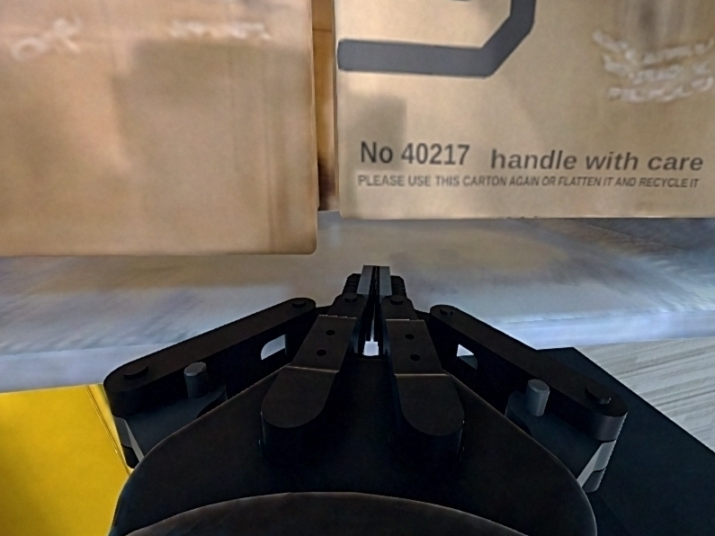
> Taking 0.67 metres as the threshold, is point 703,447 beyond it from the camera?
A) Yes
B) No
B) No
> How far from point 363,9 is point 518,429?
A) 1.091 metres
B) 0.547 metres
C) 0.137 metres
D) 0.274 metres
C) 0.137 metres
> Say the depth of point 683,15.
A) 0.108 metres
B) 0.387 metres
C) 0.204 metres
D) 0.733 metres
A) 0.108 metres
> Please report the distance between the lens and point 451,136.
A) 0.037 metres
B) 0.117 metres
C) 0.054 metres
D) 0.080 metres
B) 0.117 metres
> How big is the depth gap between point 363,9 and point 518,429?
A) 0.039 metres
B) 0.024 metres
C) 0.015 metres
A) 0.039 metres
